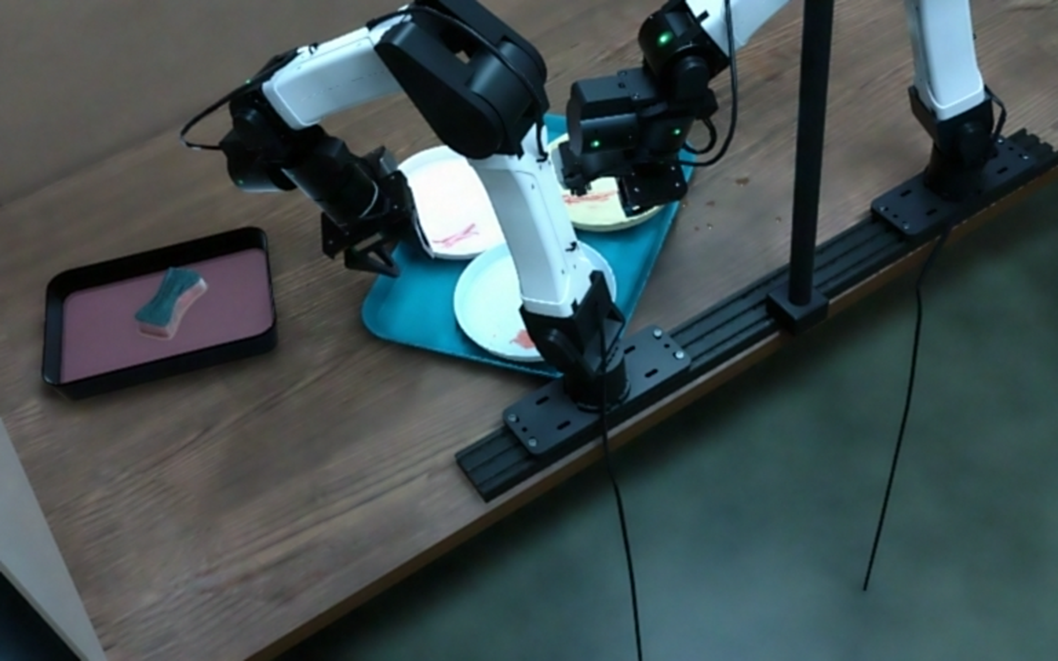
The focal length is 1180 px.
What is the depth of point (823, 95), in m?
1.050
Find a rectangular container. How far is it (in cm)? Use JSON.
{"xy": [73, 354], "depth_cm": 137.5}
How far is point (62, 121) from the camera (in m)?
1.554
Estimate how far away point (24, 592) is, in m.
0.939
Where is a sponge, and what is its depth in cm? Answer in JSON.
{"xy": [174, 300], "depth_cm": 139.0}
